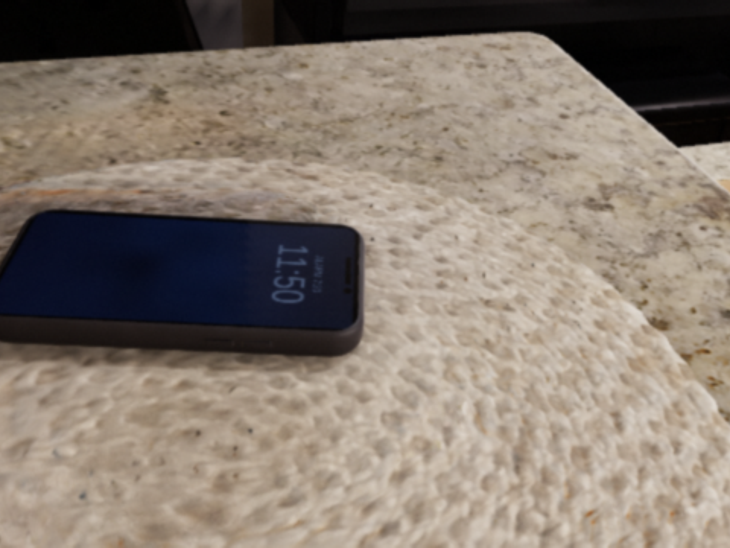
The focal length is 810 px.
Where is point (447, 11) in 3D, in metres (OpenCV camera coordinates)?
(0.145, -0.459, 1.416)

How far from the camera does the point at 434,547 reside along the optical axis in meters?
0.249

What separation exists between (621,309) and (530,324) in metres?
0.044

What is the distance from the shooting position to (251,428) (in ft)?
0.925

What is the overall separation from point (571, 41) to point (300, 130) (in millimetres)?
1628

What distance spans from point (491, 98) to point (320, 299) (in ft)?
0.802

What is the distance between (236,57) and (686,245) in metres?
0.306

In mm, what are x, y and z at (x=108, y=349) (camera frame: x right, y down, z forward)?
(-96, 28, 309)

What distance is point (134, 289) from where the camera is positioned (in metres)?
0.317

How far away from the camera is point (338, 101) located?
1.612 feet

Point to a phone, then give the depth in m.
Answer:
(251,309), 0.312 m

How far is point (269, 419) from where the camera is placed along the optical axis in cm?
28.6

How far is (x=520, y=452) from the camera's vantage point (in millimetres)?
280

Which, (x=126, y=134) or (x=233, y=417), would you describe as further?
(x=126, y=134)

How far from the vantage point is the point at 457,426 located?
0.943 feet

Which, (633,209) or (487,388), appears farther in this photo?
(633,209)

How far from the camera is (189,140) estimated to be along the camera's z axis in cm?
44.3

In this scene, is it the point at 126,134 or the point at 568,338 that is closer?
the point at 568,338
